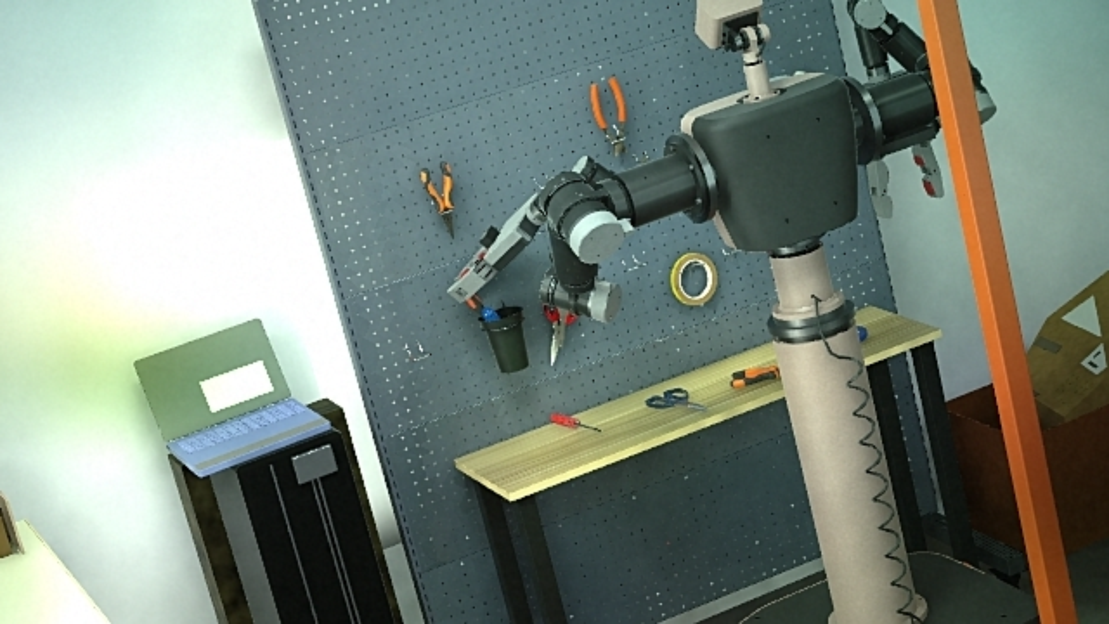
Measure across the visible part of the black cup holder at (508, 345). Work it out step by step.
Actual span ≈ 13.6 cm
Edges: (500, 308), (508, 372)
Span in the image = sqrt((508 - 500)^2 + (372 - 308)^2) = 64 px
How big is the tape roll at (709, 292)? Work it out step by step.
Actual span ≈ 10.7 cm
Edges: (693, 253), (693, 304)
Span in the image = 304 - 253 = 51 px
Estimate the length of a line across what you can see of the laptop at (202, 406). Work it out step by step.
Actual span ≈ 26.8 cm
Edges: (157, 423), (284, 376)
Span in the image = sqrt((284 - 157)^2 + (423 - 376)^2) = 135 px
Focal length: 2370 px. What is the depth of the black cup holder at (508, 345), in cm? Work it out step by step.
Distance from the camera = focal length * actual span / span in the image = 2370 * 13.6 / 64 = 503.6 cm
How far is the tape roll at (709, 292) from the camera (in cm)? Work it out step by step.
Distance from the camera = focal length * actual span / span in the image = 2370 * 10.7 / 51 = 497.2 cm
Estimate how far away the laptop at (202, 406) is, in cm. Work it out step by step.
Distance from the camera = focal length * actual span / span in the image = 2370 * 26.8 / 135 = 470.5 cm
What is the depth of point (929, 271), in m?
5.417
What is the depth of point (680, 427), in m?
4.682
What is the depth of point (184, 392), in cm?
467.2
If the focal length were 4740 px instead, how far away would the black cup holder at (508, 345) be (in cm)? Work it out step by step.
Distance from the camera = focal length * actual span / span in the image = 4740 * 13.6 / 64 = 1007.2 cm
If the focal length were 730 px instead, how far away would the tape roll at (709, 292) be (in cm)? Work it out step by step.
Distance from the camera = focal length * actual span / span in the image = 730 * 10.7 / 51 = 153.2 cm
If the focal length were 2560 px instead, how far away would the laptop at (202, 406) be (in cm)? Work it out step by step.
Distance from the camera = focal length * actual span / span in the image = 2560 * 26.8 / 135 = 508.2 cm
